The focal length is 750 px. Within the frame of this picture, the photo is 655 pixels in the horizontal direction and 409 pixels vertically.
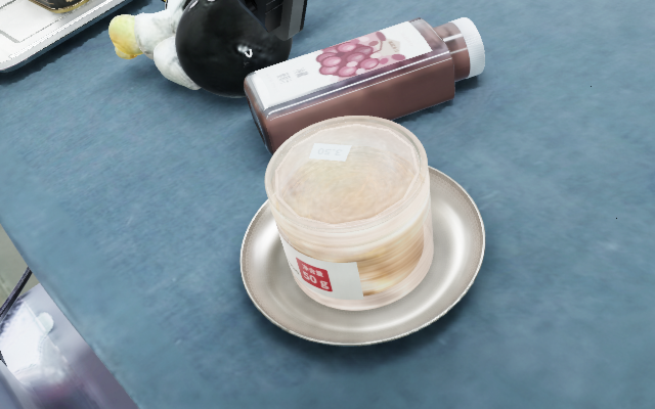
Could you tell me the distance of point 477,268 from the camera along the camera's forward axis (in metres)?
0.395

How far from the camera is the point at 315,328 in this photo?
39.8cm

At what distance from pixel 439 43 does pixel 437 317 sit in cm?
20.3

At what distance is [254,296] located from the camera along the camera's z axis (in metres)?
0.410

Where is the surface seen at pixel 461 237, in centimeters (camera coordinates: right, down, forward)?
(7.6, 1.9, 42.5)

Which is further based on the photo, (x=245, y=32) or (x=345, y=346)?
(x=245, y=32)

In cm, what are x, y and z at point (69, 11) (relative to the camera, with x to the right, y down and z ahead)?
(-23.9, -17.9, 69.1)

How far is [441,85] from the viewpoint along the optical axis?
499mm

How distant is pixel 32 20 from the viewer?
27.17 inches

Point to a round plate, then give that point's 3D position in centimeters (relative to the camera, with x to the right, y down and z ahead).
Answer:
(273,292), at (-3.0, 5.0, 42.0)

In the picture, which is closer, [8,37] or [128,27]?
[128,27]

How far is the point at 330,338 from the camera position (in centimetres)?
38.7

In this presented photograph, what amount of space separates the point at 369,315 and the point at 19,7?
0.509 m

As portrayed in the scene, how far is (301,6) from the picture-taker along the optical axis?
0.763 feet

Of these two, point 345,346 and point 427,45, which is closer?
point 345,346

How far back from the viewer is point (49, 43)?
626 mm

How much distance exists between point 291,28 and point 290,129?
24.4cm

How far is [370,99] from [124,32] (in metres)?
0.203
